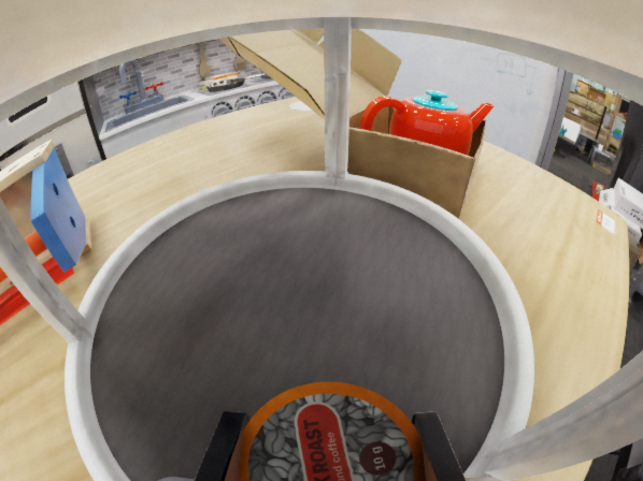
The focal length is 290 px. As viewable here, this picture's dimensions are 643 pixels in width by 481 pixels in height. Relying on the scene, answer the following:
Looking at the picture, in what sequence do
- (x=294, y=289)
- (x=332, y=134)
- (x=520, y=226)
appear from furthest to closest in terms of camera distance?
(x=520, y=226)
(x=332, y=134)
(x=294, y=289)

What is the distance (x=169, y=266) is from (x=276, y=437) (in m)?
0.168

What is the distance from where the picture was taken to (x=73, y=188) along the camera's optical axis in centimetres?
36.8

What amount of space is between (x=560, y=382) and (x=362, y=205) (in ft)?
0.699

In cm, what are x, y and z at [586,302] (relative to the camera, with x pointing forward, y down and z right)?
(17.4, 5.5, 23.7)

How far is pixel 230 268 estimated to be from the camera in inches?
7.50

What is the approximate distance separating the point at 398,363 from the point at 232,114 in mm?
598

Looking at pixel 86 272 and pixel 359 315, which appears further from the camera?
pixel 86 272

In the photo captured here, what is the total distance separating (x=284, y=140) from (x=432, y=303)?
1.146 ft

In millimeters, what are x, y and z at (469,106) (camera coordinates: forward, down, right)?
(844, -478, 518)

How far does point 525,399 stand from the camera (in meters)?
0.100

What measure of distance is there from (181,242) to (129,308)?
0.230ft

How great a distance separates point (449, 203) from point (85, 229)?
395mm

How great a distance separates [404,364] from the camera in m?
0.135

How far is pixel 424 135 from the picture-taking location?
283 millimetres

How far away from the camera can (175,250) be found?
20.6cm

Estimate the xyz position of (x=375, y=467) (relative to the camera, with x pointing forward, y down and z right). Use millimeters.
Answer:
(56, 58, 13)

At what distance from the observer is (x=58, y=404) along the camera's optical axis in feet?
0.393

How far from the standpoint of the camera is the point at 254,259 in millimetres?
197

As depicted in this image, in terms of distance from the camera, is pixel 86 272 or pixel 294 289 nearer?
pixel 294 289

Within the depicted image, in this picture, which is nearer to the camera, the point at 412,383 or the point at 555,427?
the point at 555,427

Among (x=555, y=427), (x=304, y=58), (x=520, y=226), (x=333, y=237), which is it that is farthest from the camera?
(x=304, y=58)

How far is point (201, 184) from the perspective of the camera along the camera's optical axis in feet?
1.084
